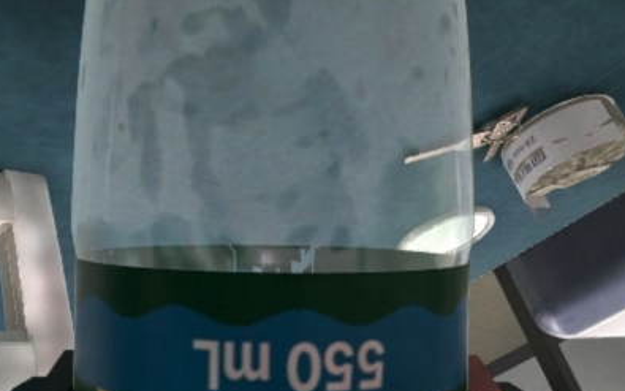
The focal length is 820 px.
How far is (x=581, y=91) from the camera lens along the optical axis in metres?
0.381

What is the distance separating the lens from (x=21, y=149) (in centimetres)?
27.3

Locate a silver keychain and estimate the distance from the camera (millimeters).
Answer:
(499, 127), 367 millimeters

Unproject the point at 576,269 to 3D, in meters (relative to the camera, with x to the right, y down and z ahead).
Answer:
(0.218, 0.061, 0.700)

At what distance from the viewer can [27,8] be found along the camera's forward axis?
0.717ft

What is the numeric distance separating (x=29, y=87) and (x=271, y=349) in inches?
6.65

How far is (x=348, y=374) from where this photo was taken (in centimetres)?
11.1

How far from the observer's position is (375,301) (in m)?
0.113

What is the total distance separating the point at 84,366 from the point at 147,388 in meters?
0.016

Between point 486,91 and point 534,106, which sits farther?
point 534,106

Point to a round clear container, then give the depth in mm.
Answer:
[540,198], 384 mm

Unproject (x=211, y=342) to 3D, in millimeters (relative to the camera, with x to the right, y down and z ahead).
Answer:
(-13, 19, 109)

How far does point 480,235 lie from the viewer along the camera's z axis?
19.54 inches

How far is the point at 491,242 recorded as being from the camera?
1.728 feet

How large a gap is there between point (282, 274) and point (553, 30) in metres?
0.249

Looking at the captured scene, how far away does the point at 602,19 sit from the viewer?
1.085 feet

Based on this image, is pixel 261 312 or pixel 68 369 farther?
pixel 68 369

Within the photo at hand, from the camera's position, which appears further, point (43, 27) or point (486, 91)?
point (486, 91)

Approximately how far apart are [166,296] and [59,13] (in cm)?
14.0
